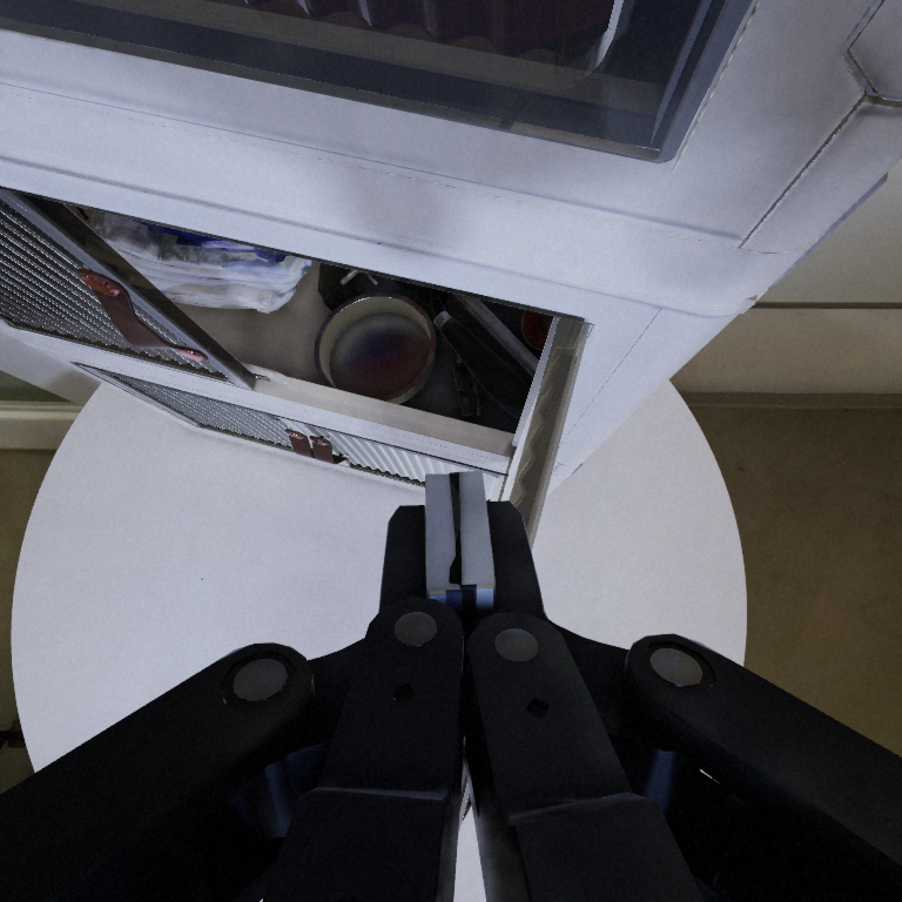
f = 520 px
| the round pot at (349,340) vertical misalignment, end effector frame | Down 5 centimeters. |
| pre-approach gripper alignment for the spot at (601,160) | Right 3 centimeters, up 6 centimeters. |
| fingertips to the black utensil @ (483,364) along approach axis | 27 centimeters. |
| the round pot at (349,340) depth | 41 centimeters. |
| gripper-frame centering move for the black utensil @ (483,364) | Right 2 centimeters, down 5 centimeters. |
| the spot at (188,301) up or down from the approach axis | Down. |
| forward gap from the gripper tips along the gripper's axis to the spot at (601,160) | 2 centimeters. |
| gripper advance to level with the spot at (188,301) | 32 centimeters. |
